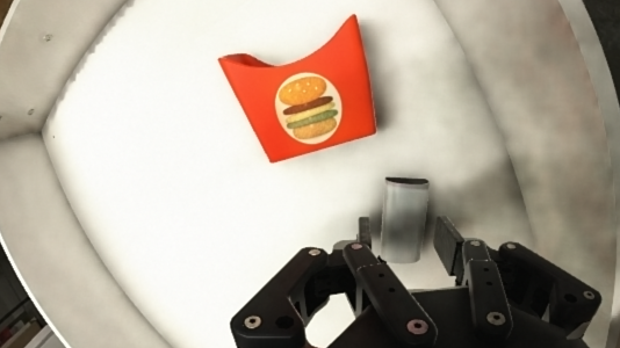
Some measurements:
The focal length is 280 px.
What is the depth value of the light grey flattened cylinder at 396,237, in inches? 6.5
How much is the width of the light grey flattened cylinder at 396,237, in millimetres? 26
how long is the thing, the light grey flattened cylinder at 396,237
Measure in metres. 0.054
